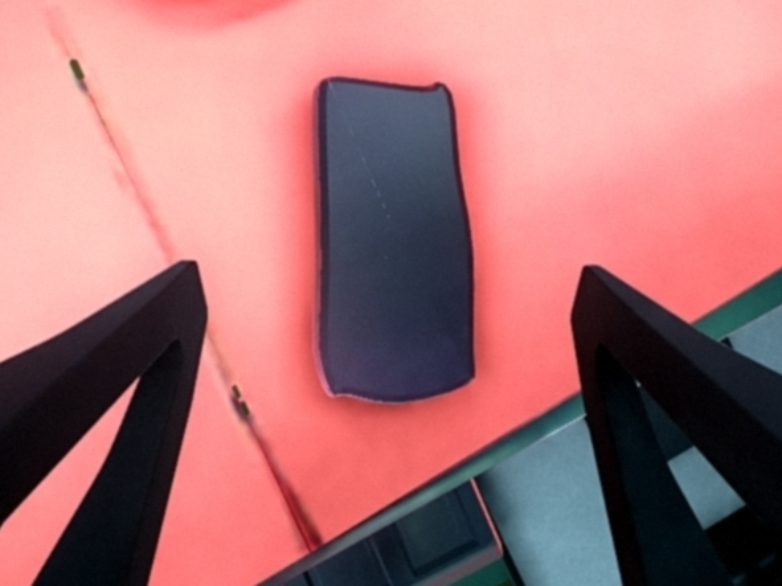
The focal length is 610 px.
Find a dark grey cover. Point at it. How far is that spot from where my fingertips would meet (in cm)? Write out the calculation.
Where the fingertips would meet: pixel (390, 288), depth ≈ 11.6 cm
Dark grey cover: pixel (383, 205), depth ≈ 16.2 cm
Forward = object depth − fingertip depth = 16.2 − 11.6 = 4.6 cm
Right of the fingertips ≈ -0.3 cm
Down from the fingertips ≈ -1.7 cm
Total distance = √(forward² + right² + down²) = √(4.6² + (-0.3)² + (-1.7)²) = 4.9 cm
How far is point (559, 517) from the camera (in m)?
0.686
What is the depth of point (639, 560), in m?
0.090
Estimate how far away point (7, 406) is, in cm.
6.3
